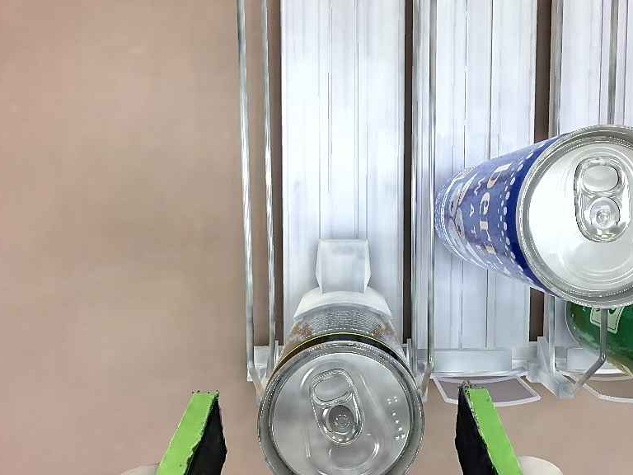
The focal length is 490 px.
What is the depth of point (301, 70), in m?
0.259
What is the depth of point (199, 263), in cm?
27.1
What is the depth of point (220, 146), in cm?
26.9
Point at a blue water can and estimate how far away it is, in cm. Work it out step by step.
Position in the image: (589, 251)
Edge pixels: (541, 141), (597, 308)
Span in the image = √((597 − 541)² + (308 − 141)²) = 176 px
True span ≈ 5.1 cm
Distance from the camera = focal length × true span ÷ span in the image = 490 × 5.1 ÷ 176 = 14.2 cm
